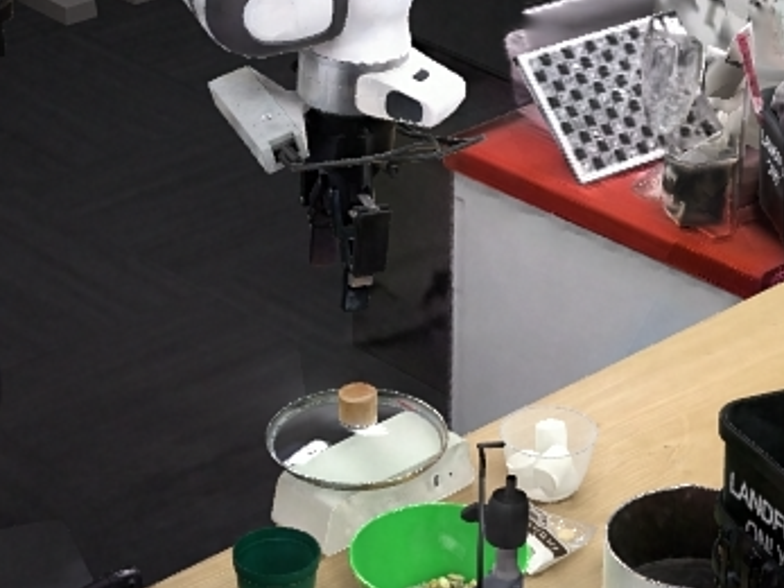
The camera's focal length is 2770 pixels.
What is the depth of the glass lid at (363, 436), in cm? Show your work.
True size: about 17.1 cm
Edge pixels: (264, 436), (449, 436)
Apparent size = 449 - 264 = 185 px
Depth = focal length * true size / apparent size = 2770 * 17.1 / 185 = 256.0 cm
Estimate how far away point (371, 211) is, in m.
2.176
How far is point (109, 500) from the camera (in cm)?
392.0
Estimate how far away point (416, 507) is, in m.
2.468
